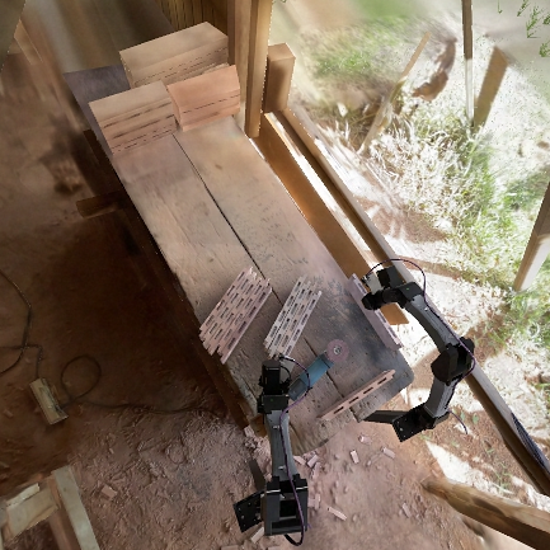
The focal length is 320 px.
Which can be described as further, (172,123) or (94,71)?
(94,71)

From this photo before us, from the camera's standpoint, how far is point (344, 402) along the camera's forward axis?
3.609ft

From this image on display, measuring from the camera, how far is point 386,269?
1.055 metres

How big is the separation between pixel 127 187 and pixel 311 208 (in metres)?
1.068

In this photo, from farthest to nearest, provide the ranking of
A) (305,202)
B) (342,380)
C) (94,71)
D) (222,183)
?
(305,202) → (94,71) → (222,183) → (342,380)

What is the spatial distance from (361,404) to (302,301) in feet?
1.456

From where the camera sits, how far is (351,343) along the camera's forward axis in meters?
1.266

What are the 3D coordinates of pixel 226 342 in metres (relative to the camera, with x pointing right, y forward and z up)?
(-0.163, 1.129, -0.240)

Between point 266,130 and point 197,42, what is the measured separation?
656mm

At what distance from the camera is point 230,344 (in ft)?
3.845

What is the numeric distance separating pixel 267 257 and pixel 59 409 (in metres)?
1.342

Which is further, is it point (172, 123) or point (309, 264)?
point (172, 123)

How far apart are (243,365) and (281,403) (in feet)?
1.149

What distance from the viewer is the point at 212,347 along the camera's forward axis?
1.117m

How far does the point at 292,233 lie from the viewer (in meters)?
1.425

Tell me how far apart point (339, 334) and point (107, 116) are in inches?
50.42

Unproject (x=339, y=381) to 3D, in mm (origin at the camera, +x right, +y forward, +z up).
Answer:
(256, 1203, -409)

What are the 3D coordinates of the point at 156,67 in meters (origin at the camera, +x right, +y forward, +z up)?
(-0.526, 1.478, 0.939)

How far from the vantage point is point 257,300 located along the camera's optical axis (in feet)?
3.943

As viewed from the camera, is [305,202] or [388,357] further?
[305,202]

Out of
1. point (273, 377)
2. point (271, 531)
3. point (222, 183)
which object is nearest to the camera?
point (271, 531)

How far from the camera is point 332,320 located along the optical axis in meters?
1.292

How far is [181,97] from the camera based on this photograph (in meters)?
1.470
